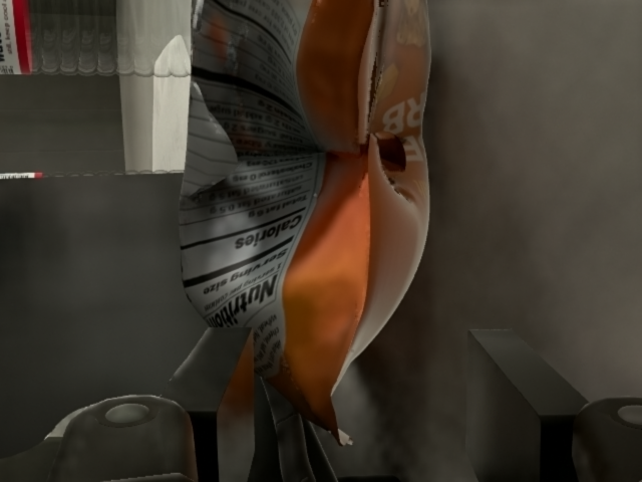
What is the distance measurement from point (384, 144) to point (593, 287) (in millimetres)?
49

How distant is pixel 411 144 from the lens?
0.16 m

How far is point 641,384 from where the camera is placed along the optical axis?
110 mm

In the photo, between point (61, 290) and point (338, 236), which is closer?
point (338, 236)

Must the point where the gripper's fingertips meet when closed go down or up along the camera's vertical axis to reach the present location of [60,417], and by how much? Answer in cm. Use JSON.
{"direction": "down", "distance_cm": 2.4}

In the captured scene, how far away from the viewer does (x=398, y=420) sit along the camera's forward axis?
0.20 m

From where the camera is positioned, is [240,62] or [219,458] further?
[240,62]

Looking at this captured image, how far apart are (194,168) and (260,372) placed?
0.05 metres

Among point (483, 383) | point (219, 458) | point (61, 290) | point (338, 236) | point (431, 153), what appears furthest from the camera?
point (61, 290)

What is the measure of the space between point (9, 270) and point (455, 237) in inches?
6.60

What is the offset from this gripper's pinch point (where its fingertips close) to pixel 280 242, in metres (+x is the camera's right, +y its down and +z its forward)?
(-0.014, -0.023, 0.027)

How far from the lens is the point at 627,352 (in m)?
0.11

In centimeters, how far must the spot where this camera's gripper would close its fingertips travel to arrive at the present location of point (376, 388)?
9.9

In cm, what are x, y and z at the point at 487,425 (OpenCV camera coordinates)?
(2.3, 2.6, 9.8)

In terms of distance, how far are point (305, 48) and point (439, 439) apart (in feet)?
0.34

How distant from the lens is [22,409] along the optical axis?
0.612ft

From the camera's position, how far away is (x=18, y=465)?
68mm

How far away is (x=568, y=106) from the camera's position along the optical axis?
4.78 inches

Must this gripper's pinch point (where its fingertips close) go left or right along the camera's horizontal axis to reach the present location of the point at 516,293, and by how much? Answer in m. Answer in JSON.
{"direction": "right", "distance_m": 0.033}

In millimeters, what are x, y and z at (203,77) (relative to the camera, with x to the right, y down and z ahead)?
(-25, -35, 146)

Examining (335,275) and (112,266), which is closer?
(335,275)

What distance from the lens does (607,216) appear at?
0.11m

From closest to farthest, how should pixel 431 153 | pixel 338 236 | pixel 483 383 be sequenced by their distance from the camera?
pixel 483 383 < pixel 338 236 < pixel 431 153

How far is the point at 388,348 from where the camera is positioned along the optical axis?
19.9 cm

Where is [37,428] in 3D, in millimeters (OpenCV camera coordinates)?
(-74, 49, 181)

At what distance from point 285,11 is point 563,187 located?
0.204ft

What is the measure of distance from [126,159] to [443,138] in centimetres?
94.3
